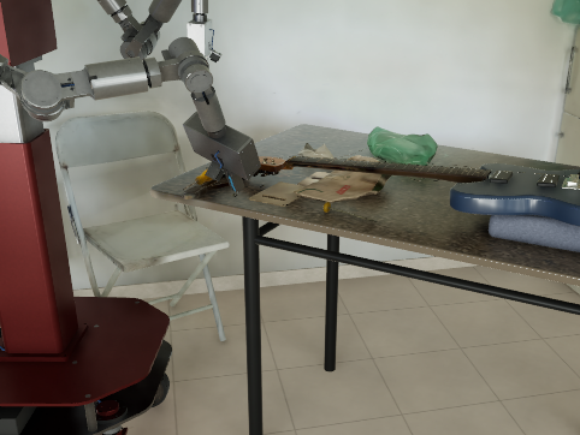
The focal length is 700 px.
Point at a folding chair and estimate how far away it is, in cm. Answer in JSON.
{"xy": [122, 249], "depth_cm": 207.0}
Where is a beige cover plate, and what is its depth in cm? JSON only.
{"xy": [288, 194], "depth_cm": 155.9}
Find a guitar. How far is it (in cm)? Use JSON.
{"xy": [579, 207], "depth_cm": 128.3}
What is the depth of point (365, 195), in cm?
158.2
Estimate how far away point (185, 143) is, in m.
2.501
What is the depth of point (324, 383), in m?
2.238
